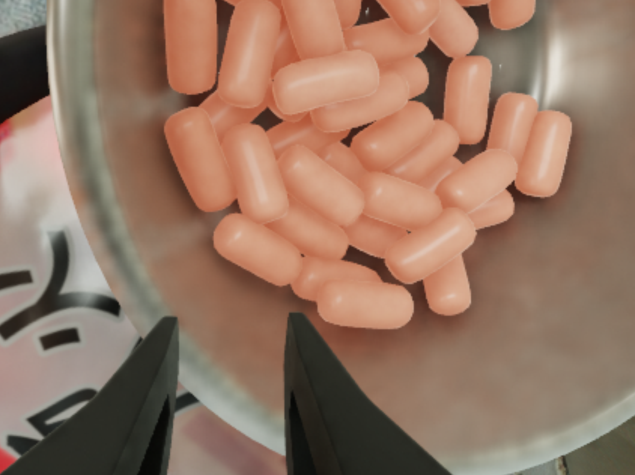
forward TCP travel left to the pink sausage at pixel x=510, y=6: 17 centimeters
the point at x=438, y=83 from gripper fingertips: 19 centimeters
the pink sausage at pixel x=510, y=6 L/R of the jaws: right
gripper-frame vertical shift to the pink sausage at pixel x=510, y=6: up 3 centimeters
